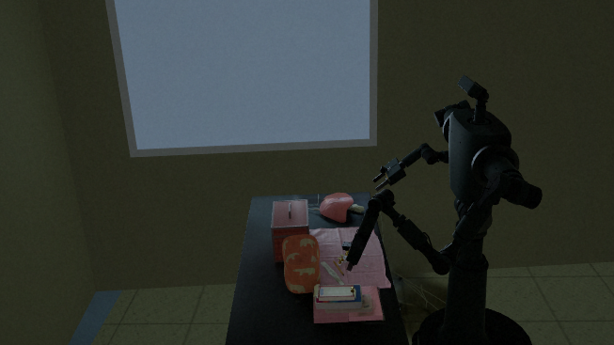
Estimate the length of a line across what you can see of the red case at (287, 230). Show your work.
Physical span ≈ 15.2 cm
Opposite edges: (270, 231), (309, 229)
Span in the image = √((309 - 270)² + (231 - 229)²) = 39 px
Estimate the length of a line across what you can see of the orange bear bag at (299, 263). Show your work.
Physical span ≈ 12.6 cm
Opposite edges: (284, 264), (318, 263)
Span in the image = √((318 - 284)² + (264 - 263)²) = 34 px
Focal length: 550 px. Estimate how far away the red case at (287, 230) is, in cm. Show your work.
Distance from the camera = focal length · physical span / span in the image = 550 · 15.2 / 39 = 214.4 cm
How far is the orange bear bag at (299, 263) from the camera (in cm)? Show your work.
Distance from the camera = focal length · physical span / span in the image = 550 · 12.6 / 34 = 203.8 cm
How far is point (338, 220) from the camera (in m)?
2.503
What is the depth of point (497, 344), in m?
2.381
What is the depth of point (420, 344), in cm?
241.9
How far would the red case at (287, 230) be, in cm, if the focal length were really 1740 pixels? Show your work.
Distance from the camera = focal length · physical span / span in the image = 1740 · 15.2 / 39 = 678.2 cm
